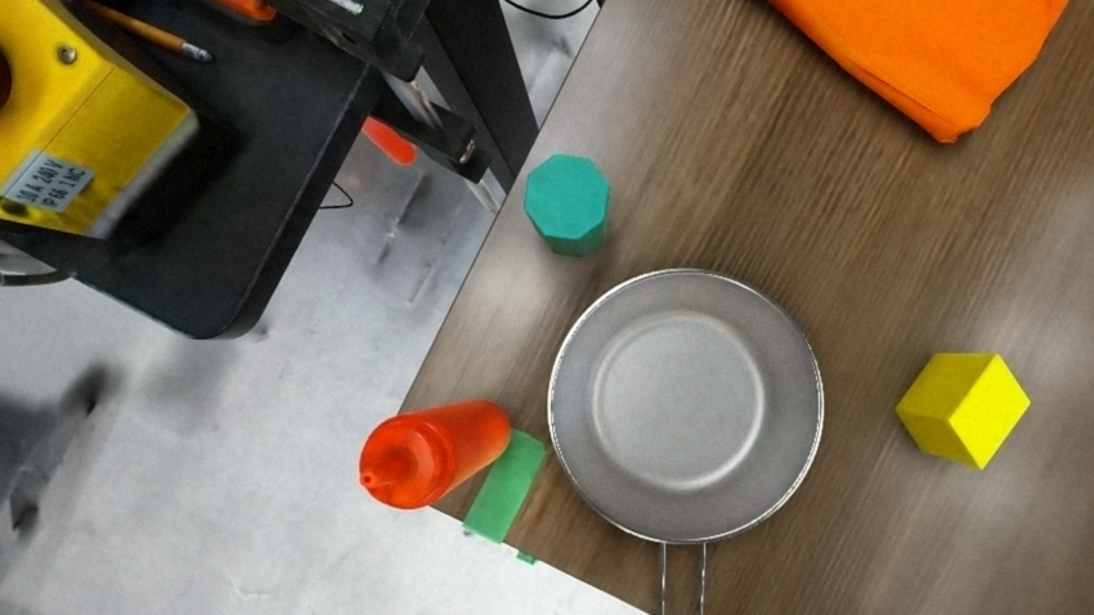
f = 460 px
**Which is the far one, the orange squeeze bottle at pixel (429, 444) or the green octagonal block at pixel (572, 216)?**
The green octagonal block.

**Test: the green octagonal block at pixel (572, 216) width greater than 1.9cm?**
Yes.

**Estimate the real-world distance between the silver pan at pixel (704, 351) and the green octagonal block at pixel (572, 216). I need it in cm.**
10cm.

